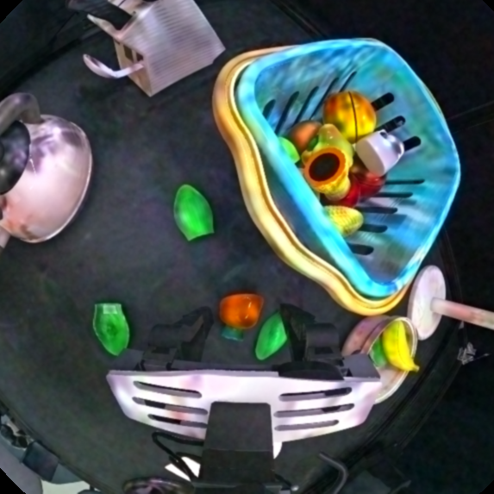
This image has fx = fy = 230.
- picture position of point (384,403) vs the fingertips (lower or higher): Lower.
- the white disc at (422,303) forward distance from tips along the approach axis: 0.10 m.
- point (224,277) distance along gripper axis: 0.03 m.
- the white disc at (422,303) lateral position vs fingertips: Right by 0.29 m.
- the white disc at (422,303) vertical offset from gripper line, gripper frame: Down by 0.06 m.
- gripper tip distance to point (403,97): 0.30 m.
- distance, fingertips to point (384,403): 0.35 m.
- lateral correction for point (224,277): Left.
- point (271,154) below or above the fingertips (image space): Above.
